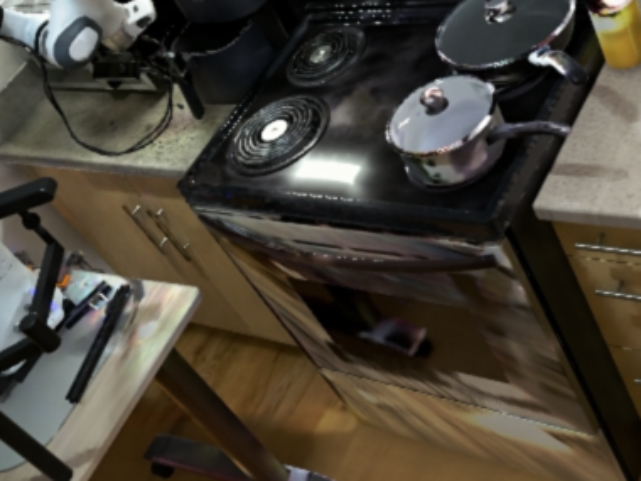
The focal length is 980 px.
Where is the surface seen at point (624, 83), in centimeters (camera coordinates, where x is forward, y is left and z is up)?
(170.2, -53.7, 27.7)

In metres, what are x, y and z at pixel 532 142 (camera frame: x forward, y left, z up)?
(1.621, -0.354, 0.164)

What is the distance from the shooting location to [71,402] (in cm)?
186.6

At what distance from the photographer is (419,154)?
1589mm

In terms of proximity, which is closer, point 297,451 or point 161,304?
point 161,304

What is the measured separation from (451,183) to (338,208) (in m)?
0.225

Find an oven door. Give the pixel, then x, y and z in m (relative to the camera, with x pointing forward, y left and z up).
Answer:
(444, 296), at (1.805, -0.229, -0.103)

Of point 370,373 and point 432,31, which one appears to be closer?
point 432,31

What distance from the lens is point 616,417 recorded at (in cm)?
200.9

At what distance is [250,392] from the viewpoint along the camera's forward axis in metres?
2.878

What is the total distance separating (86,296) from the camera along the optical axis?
2.045 m

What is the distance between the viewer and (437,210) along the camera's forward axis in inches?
63.59

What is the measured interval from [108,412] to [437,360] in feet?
2.204

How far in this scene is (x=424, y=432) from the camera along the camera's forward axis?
2.411m

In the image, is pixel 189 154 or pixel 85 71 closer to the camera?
pixel 189 154

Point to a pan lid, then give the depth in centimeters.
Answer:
(523, 29), 170.4 centimeters

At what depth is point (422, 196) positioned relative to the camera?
1.674 m

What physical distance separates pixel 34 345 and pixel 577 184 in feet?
2.961

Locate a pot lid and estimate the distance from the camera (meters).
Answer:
(424, 118), 1.620 meters

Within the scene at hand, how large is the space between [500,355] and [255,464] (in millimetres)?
749
